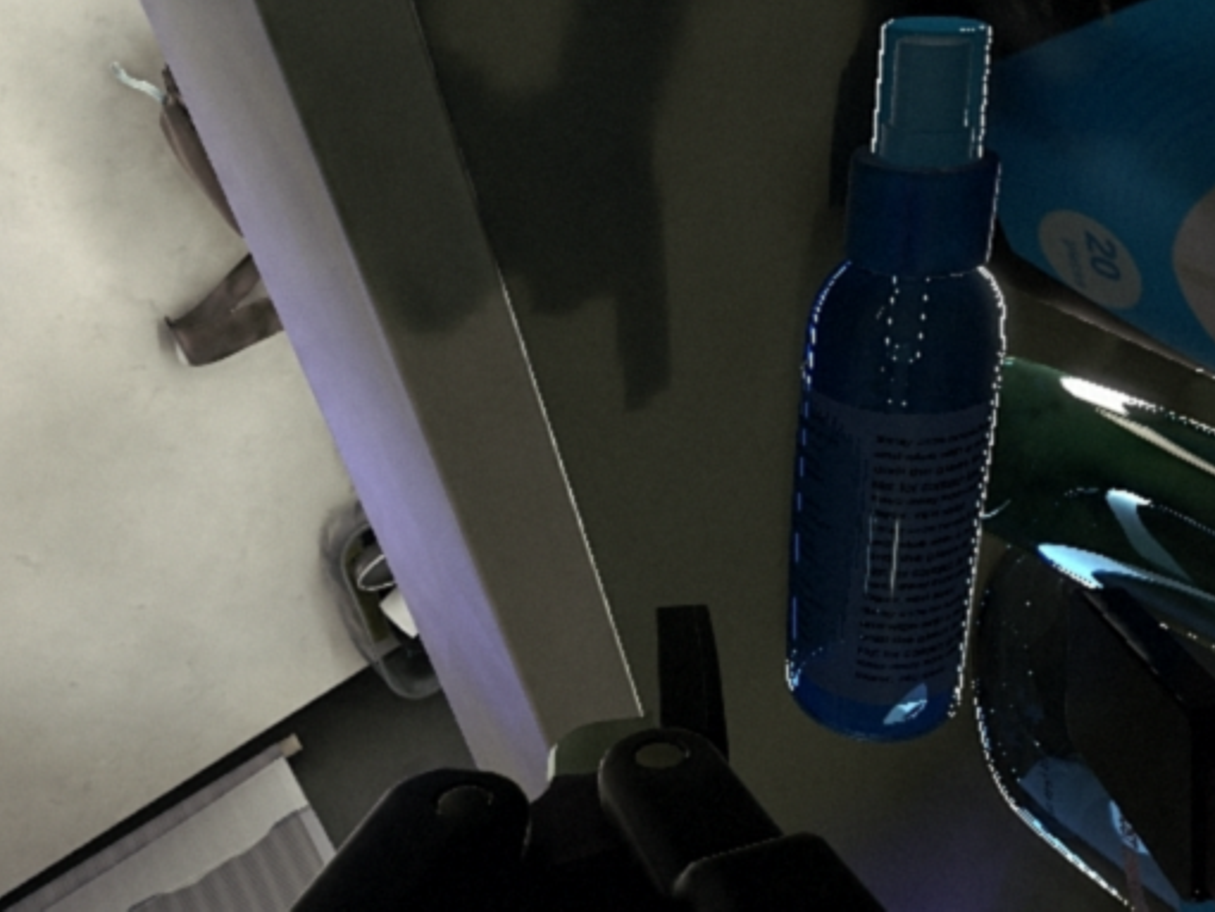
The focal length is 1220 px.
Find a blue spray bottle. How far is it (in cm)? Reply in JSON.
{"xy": [856, 613], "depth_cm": 20.6}
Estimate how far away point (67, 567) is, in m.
0.699
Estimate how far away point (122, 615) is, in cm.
72.8
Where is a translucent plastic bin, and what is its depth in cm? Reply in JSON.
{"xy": [332, 539], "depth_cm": 76.9}
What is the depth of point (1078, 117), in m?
0.187
